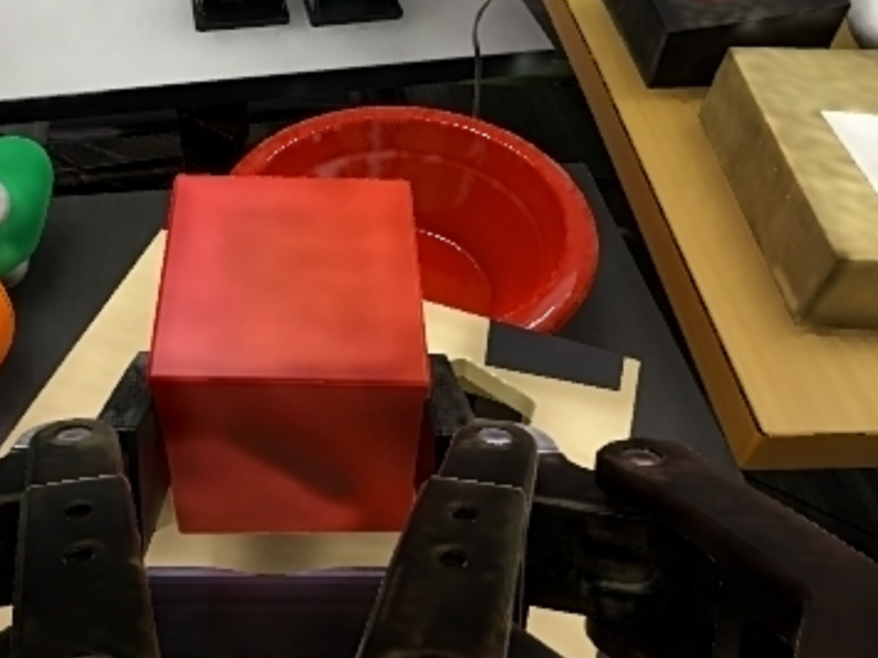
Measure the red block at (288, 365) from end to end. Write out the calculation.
Physical size ≈ 6.8 cm
Edges: (288, 178), (288, 534)
Apparent size = 534 − 178 = 356 px
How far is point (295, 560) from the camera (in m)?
0.196
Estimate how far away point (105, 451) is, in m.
0.117
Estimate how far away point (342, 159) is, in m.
0.466
